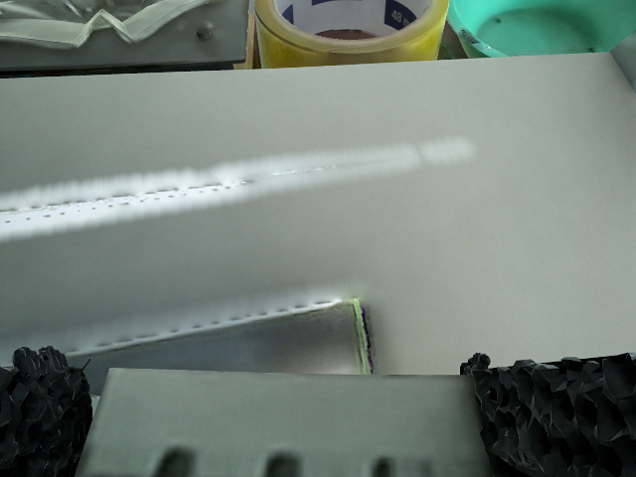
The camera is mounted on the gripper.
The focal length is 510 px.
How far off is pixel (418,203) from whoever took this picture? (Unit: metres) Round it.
Around 0.19 metres
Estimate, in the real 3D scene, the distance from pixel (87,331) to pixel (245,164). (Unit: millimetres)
Around 78 millimetres
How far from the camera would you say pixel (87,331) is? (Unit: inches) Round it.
Around 6 inches
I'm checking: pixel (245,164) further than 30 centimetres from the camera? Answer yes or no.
No
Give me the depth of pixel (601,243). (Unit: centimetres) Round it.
Around 19 centimetres
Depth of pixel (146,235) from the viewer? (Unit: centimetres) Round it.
Around 17 centimetres
